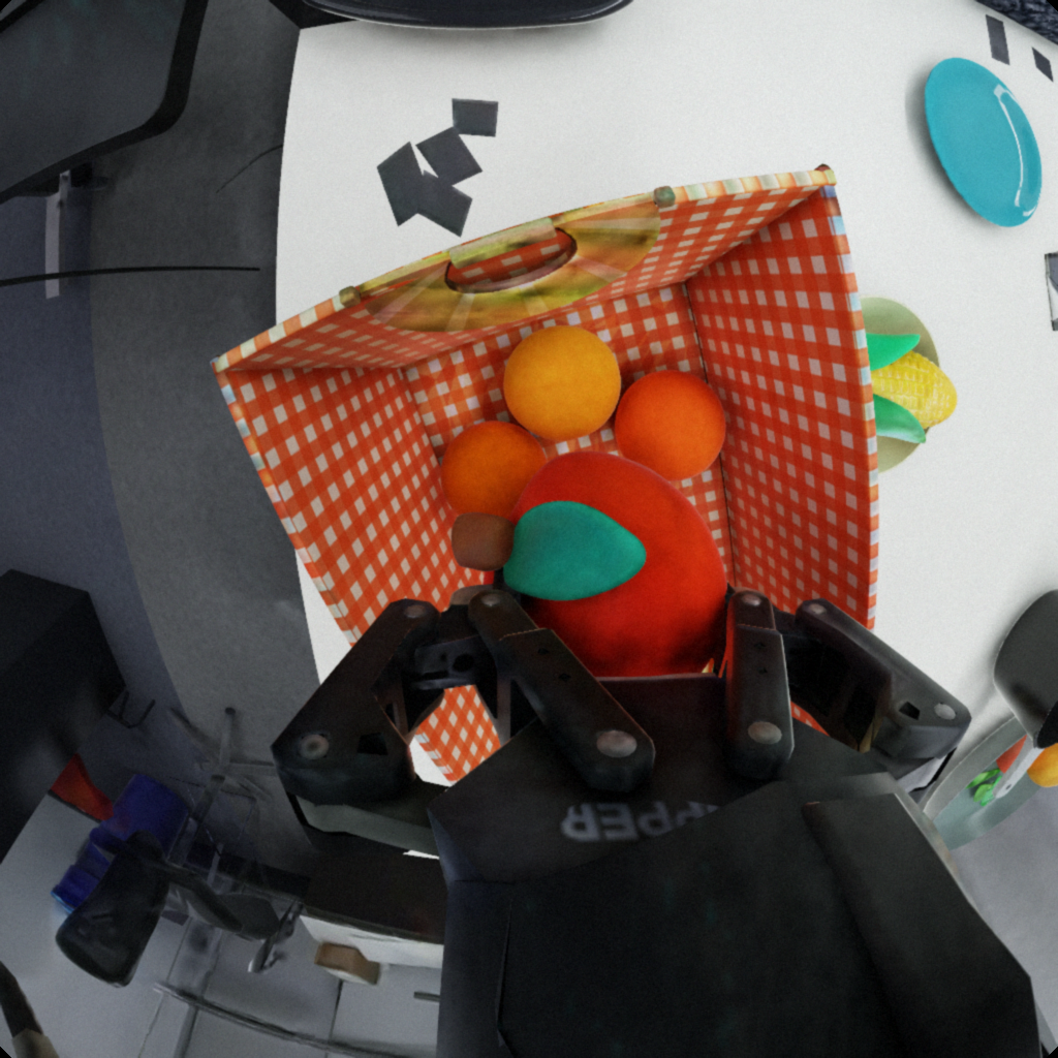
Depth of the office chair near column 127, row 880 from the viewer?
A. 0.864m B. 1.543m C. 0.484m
A. 0.864m
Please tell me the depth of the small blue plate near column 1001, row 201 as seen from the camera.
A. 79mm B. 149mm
B. 149mm
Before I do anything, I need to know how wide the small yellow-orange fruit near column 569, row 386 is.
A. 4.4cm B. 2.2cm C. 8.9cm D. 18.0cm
A. 4.4cm
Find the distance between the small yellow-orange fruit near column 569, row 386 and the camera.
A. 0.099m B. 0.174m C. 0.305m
B. 0.174m
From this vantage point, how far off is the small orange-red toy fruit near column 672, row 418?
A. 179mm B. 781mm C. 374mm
A. 179mm
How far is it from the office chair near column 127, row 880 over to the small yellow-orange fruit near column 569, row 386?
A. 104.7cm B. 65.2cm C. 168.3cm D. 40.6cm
C. 168.3cm
